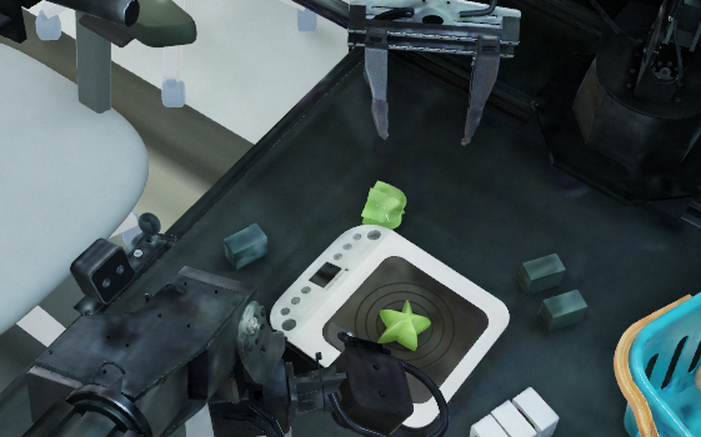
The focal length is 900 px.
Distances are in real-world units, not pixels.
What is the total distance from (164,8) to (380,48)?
0.514 m

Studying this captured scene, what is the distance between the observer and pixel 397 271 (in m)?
0.835

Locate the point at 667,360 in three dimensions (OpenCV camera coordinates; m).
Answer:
(0.267, 0.120, 0.758)

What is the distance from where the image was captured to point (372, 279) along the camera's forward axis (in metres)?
0.829

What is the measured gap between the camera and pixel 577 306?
0.824 meters

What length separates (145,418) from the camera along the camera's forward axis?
39.9 centimetres

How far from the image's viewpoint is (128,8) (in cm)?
83.1

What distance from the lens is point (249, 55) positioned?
2105 millimetres

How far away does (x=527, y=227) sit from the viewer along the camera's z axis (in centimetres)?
91.1

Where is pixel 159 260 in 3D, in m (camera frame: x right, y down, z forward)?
(-0.185, 0.041, 0.872)

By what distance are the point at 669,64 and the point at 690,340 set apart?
0.828 feet

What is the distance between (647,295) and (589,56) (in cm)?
29.4

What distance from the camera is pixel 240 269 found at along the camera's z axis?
870mm

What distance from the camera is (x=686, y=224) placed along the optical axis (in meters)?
0.917

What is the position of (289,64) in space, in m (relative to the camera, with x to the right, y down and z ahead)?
(-0.142, -0.355, 2.093)
